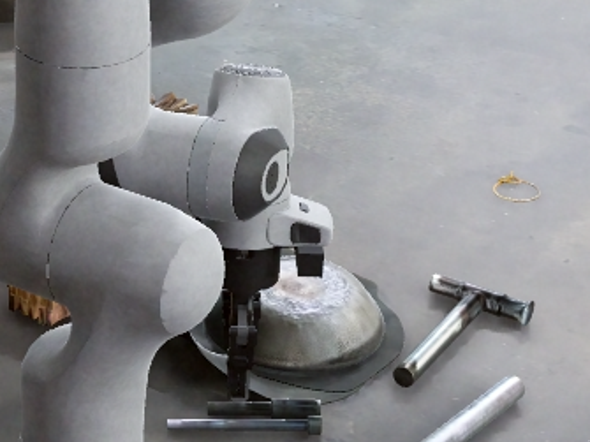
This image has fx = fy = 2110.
proximity winner point (486, 2) vs the grey steel hammer located at (435, 344):
grey steel hammer located at (435, 344)
point (132, 434) vs point (173, 414) closest:
point (132, 434)
estimated depth of point (221, 36) (cm):
310
farther object (point (270, 118) | point (541, 34)):
point (541, 34)
sensor-to-point (32, 134) distance (cm):
170
spatial distance point (221, 36) to point (486, 2) (cm):
45
